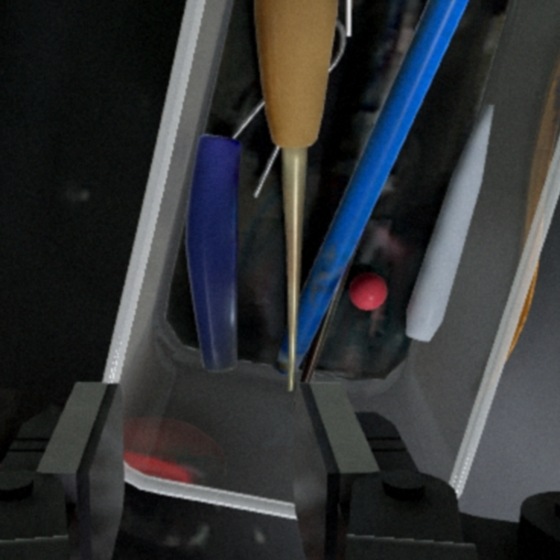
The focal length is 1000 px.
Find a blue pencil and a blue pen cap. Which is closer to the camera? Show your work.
Blue pencil: at (407, 93), depth ≈ 20.4 cm
Blue pen cap: at (204, 248), depth ≈ 22.9 cm
Compare the depths: 20.4 < 22.9
Closer to the camera: blue pencil
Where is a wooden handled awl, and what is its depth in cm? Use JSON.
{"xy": [291, 37], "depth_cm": 21.1}
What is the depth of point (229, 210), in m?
0.229
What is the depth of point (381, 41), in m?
0.223
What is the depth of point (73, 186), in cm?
25.2
